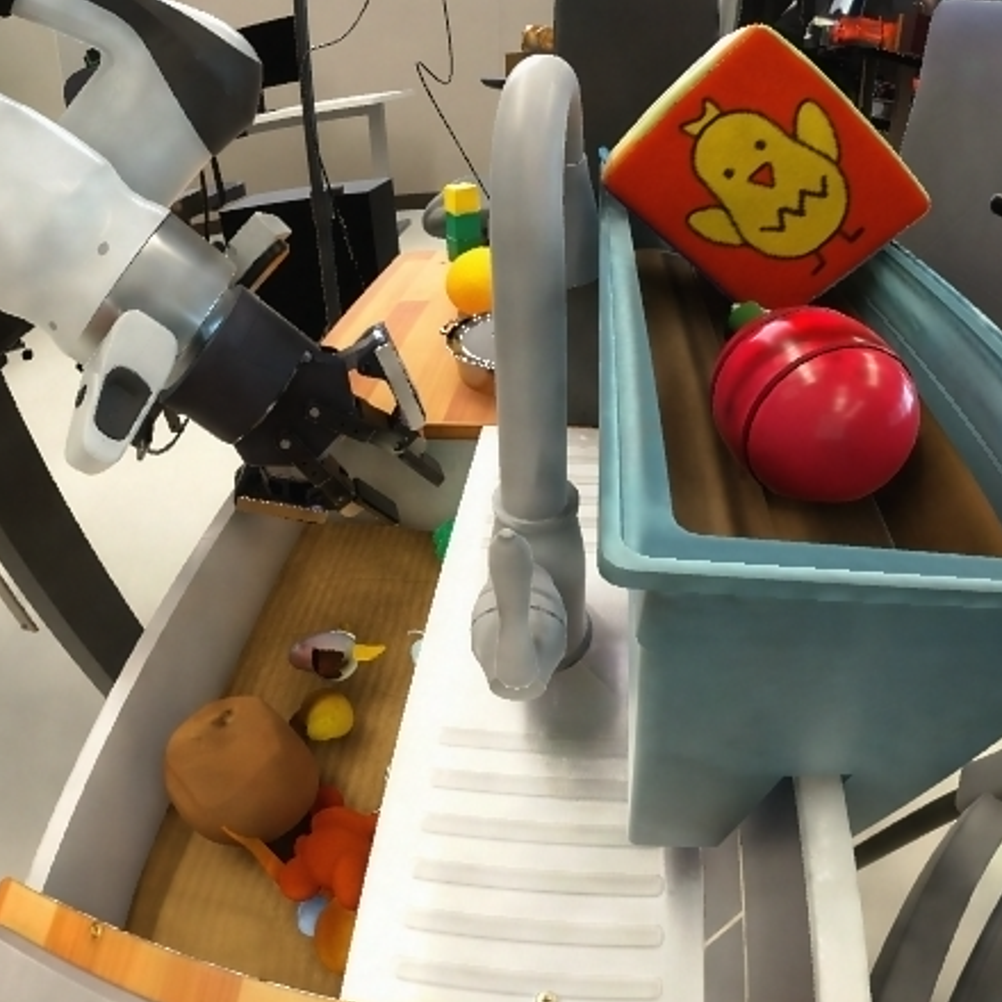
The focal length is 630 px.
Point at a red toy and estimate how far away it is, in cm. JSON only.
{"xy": [825, 417], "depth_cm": 11.8}
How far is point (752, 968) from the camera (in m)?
0.12
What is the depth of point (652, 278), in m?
0.23
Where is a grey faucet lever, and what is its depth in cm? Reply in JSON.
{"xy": [520, 602], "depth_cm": 17.5}
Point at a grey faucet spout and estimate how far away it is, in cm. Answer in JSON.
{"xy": [524, 181], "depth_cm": 13.8}
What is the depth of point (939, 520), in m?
0.12
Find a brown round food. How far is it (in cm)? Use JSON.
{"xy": [222, 764], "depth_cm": 25.9}
